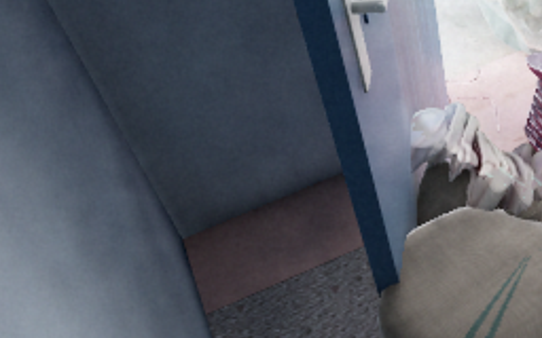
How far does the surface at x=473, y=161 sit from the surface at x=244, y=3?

0.71 meters

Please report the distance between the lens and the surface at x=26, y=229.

0.98 meters

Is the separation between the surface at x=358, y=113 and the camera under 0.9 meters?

no

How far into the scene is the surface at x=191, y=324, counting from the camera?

1.90 meters

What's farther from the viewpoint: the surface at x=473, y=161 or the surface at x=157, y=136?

the surface at x=157, y=136

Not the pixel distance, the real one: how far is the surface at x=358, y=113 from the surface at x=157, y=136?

1.05 meters

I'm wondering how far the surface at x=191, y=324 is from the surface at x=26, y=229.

0.96 meters

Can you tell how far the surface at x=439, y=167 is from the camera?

1.65 meters

